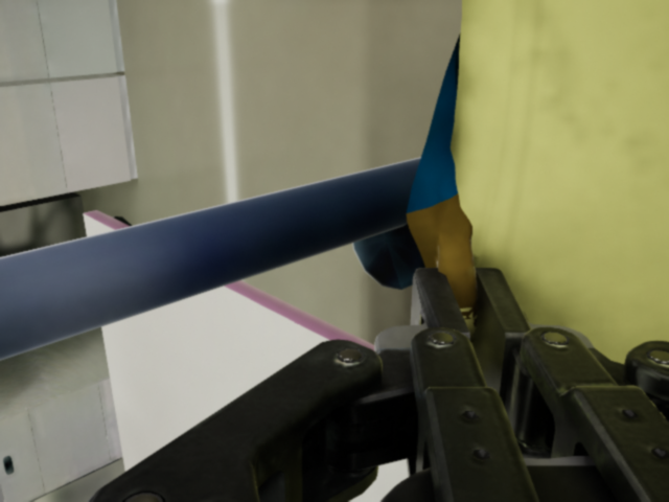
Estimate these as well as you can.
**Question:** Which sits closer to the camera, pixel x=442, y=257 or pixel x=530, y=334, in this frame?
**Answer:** pixel x=530, y=334

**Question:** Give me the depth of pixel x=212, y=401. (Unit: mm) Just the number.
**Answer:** 925

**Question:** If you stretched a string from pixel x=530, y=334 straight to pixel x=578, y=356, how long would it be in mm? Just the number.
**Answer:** 11

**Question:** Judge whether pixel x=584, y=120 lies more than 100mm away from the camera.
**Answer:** yes

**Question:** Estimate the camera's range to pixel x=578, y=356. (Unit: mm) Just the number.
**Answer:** 120

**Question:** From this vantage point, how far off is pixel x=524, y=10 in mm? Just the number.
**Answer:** 152

